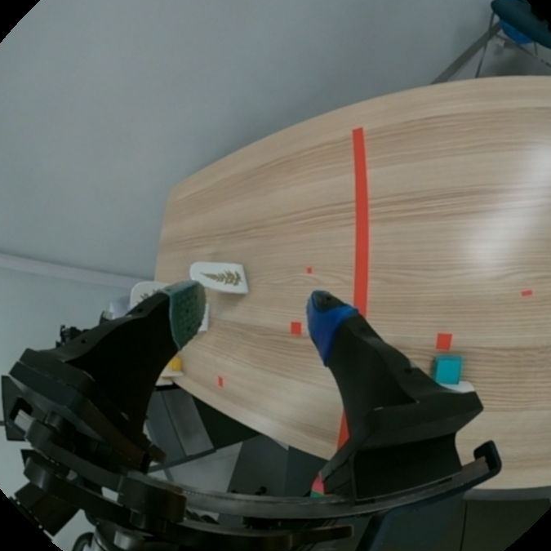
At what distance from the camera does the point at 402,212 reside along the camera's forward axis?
0.29 meters

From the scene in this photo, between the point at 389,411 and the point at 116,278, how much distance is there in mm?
1189

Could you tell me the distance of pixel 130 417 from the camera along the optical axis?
0.07m

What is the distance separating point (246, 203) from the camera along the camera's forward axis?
0.50 m

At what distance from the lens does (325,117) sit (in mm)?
395

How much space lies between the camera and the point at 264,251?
444 mm

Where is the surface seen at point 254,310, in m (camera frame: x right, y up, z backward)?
(-0.038, -0.063, -0.442)

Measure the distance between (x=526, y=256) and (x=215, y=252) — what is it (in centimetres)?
55.5

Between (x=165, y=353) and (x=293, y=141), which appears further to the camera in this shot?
(x=293, y=141)

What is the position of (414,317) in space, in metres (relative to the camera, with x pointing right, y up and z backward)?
(0.171, -0.053, -0.271)

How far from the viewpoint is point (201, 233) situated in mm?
591

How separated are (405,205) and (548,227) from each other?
20.4 cm

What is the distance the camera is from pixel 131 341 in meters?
0.07

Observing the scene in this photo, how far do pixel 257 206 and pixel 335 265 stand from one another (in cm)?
21.1

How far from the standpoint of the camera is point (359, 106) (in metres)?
0.35

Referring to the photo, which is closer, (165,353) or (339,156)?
(165,353)

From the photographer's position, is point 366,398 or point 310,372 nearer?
point 366,398
